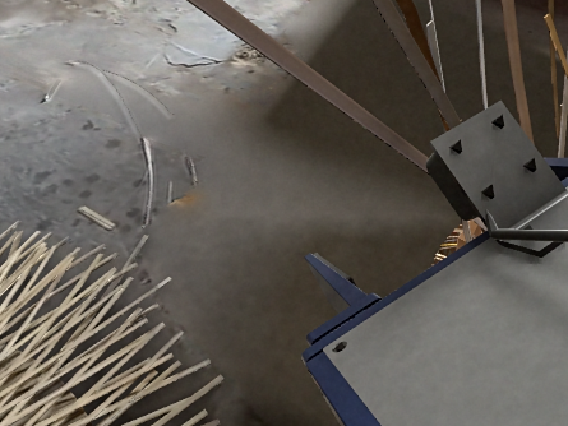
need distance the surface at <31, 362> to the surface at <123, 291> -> About 3.7in
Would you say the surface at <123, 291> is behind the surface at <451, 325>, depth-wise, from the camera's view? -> Yes
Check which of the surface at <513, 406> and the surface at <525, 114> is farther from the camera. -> The surface at <525, 114>
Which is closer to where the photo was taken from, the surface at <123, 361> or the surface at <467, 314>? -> The surface at <467, 314>
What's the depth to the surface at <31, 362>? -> About 19.1in
